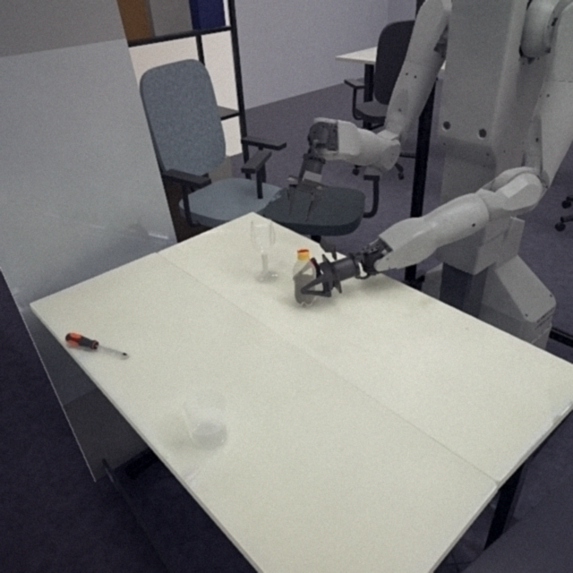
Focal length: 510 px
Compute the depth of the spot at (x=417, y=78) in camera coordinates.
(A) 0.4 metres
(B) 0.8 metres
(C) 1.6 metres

C

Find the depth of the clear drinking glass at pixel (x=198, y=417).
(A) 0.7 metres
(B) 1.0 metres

B

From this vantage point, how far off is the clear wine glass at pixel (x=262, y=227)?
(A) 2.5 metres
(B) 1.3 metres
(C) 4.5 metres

B

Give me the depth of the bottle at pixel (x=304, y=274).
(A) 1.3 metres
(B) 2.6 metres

A

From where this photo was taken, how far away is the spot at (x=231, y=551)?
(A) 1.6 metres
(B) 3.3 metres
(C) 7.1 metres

A

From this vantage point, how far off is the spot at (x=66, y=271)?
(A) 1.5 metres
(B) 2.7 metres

A

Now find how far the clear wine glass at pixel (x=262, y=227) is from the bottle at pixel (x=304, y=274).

0.2 metres.

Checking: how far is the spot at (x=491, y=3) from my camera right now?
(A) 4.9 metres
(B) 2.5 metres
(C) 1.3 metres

C

